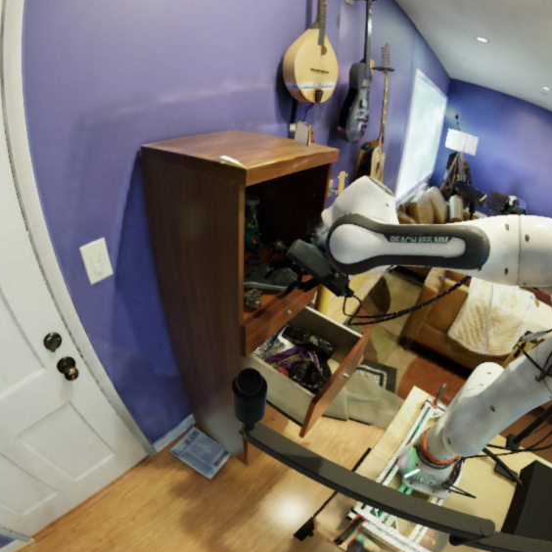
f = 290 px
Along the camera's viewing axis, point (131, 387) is 1036 mm out.
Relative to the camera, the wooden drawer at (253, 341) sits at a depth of 782 mm.
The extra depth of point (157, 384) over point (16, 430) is 538 mm.
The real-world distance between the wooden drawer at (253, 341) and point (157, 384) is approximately 664 mm.
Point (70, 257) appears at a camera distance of 660 mm.
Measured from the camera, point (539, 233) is 287 mm away.
